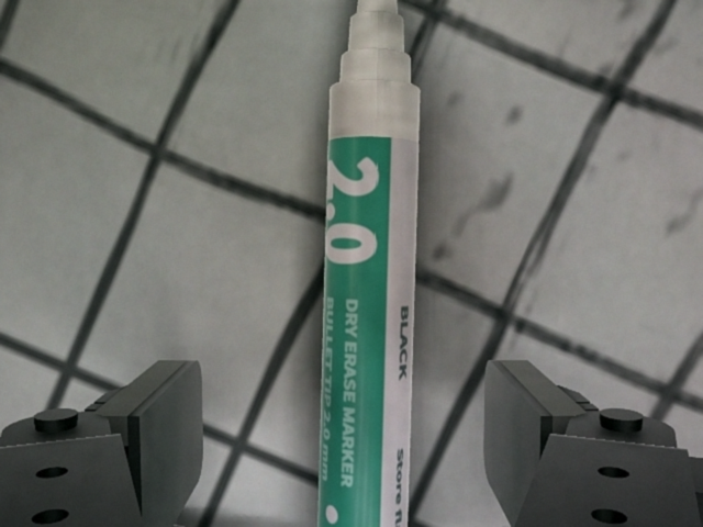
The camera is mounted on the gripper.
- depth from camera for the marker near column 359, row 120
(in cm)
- 12.9 cm.
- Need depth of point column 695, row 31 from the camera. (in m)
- 0.144 m.
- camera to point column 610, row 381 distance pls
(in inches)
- 6.0 in.
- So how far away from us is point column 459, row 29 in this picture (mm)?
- 145 mm.
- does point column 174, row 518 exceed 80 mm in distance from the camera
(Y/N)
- Y.
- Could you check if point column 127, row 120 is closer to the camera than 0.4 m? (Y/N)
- Y.
